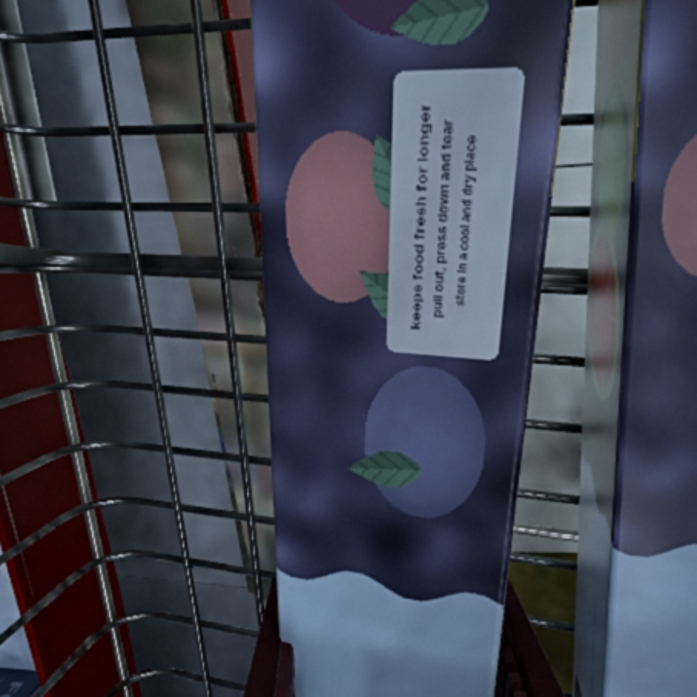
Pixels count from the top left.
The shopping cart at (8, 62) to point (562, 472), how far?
~55.8 centimeters

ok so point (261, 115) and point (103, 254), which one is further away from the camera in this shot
Point (103, 254)

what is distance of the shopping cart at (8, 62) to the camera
~17.0 centimeters

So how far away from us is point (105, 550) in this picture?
~26.6 centimeters

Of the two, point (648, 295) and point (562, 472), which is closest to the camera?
Point (648, 295)

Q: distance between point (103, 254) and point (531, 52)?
~14.2 centimeters

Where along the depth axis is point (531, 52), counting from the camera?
~7.2 centimeters

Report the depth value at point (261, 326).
~45.9 centimeters

